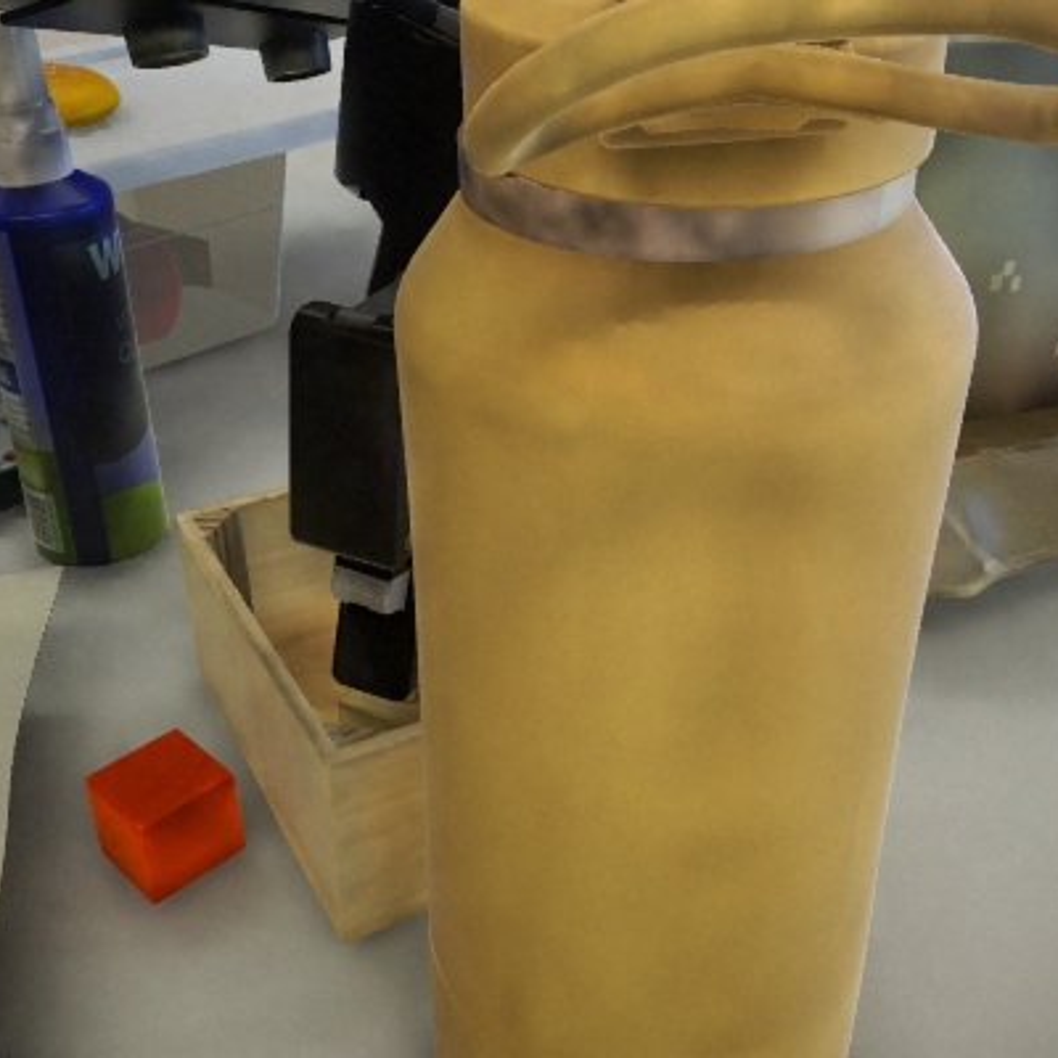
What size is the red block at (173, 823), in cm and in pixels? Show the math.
Physical size: about 3.8 cm
Endpoints: (130, 751), (203, 872)
Size in pixels = sqrt((203 - 130)^2 + (872 - 751)^2) = 141 px
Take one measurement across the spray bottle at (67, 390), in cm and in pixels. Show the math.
Physical size: about 14.0 cm
Endpoints: (32, 185), (97, 565)
Size in pixels = sqrt((97 - 32)^2 + (565 - 185)^2) = 386 px
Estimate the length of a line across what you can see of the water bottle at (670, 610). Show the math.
Physical size: about 8.1 cm
Endpoints: (415, 587), (917, 634)
Size in pixels = sqrt((917 - 415)^2 + (634 - 587)^2) = 504 px
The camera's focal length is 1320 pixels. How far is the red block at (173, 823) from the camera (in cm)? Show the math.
Distance from the camera = focal length * physical size / size in pixels = 1320 * 3.8 / 141 = 35.6 cm
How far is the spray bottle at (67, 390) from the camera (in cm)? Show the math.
Distance from the camera = focal length * physical size / size in pixels = 1320 * 14.0 / 386 = 47.9 cm
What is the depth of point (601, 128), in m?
0.141
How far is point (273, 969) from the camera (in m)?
0.332
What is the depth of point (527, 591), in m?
0.195
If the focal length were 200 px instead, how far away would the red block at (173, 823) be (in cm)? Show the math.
Distance from the camera = focal length * physical size / size in pixels = 200 * 3.8 / 141 = 5.4 cm
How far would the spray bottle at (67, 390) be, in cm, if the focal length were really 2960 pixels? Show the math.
Distance from the camera = focal length * physical size / size in pixels = 2960 * 14.0 / 386 = 107.4 cm
